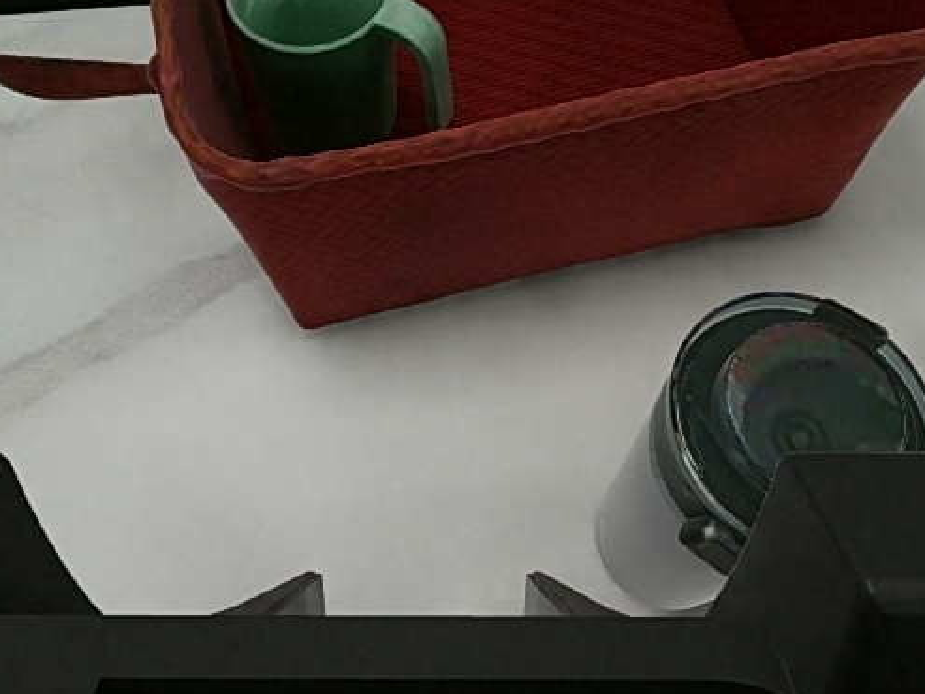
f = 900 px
Along the approach direction, how far is the spot at pixel (905, 279) past the fingertips, in cm? Roughly is fine. 33 cm
Need depth of the green mug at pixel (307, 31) from the camera. Use cm. Roughly is fine. 54 cm
After going 3.8 cm forward, am I still short of the spot at pixel (822, 433)? (yes/no) Yes
Where does the green mug sit laterally compared with the fingertips, in cm? Roughly is fine. Left 8 cm
If you want to line up with the spot at pixel (822, 433), is it a left or a right move? Right
